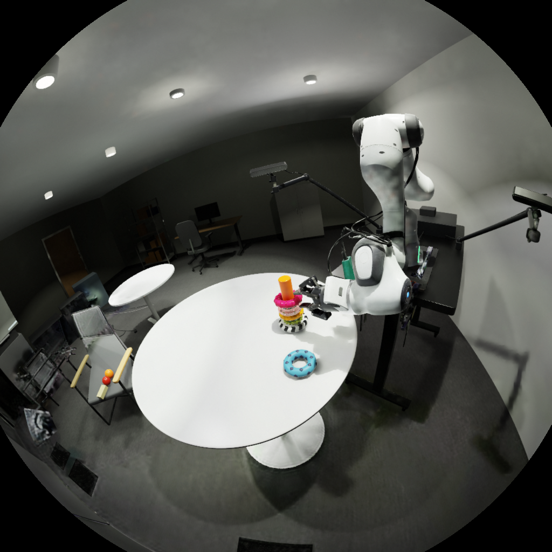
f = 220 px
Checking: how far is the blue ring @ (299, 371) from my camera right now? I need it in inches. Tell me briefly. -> I'd say 21.4 inches.
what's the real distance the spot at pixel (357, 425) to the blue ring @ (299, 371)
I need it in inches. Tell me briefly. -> It's about 45.8 inches.
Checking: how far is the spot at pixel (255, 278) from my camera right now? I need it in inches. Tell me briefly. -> Somewhere near 44.9 inches.
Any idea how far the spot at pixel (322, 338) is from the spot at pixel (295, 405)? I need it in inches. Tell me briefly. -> roughly 9.8 inches
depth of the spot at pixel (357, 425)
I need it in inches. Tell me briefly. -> Looks like 47.5 inches.
